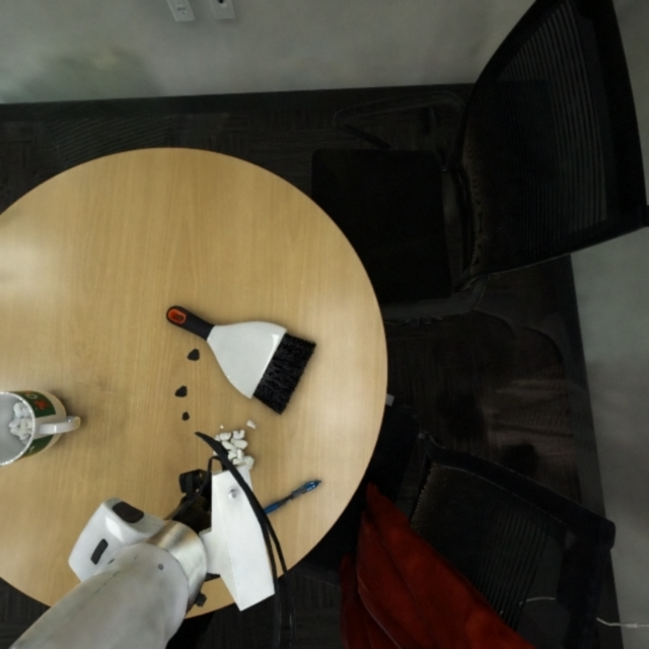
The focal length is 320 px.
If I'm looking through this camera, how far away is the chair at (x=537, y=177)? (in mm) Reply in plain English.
The distance between the lens and the chair at (x=537, y=177) is 581 mm.
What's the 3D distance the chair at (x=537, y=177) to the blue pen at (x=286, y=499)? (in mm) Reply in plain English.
The segment joining the chair at (x=537, y=177) and the blue pen at (x=286, y=499) has a length of 740 mm.
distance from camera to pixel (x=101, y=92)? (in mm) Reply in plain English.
Pixel (x=101, y=92) sits 1373 mm from the camera.
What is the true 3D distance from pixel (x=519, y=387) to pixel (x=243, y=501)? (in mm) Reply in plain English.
The estimated distance from pixel (x=243, y=501) to pixel (x=519, y=387) is 1331 mm.
